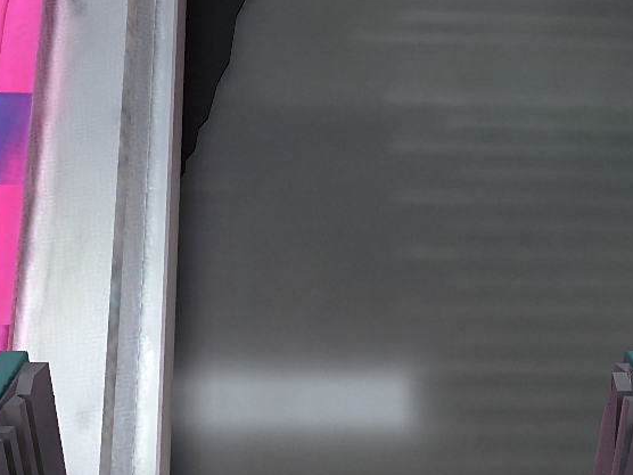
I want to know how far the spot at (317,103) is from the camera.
277 mm
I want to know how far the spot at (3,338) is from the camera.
237 mm
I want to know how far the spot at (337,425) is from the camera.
242 mm
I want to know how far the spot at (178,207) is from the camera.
254 mm
